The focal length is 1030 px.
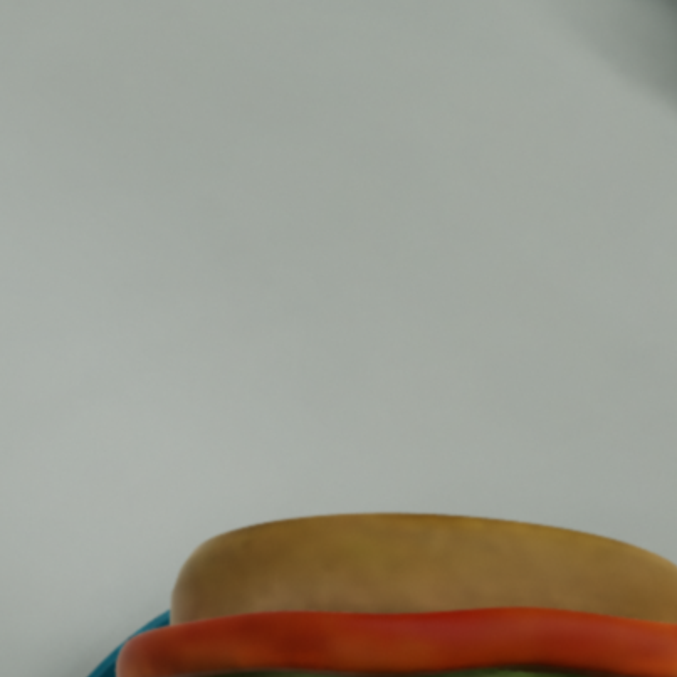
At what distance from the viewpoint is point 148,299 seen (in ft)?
0.681

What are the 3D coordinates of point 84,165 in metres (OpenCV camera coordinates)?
(-0.055, -0.038, 0.227)

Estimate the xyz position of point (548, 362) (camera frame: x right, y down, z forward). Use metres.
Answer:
(0.044, 0.005, 0.219)

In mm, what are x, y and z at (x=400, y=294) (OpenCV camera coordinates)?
(13, -9, 222)

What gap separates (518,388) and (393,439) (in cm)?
3.1

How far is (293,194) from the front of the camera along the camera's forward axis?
0.234 meters

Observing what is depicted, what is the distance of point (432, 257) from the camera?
23.0 cm

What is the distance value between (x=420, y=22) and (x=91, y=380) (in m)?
0.147

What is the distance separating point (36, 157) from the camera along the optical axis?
0.225 m

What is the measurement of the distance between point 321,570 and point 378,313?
119 millimetres

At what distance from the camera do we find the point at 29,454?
0.595ft

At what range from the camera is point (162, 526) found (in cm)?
17.8

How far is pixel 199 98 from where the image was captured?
0.811 feet

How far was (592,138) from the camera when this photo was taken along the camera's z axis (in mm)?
268

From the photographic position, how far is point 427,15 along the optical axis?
28.6 centimetres

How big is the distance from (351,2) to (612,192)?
88 mm

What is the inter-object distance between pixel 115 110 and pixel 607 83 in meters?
0.133
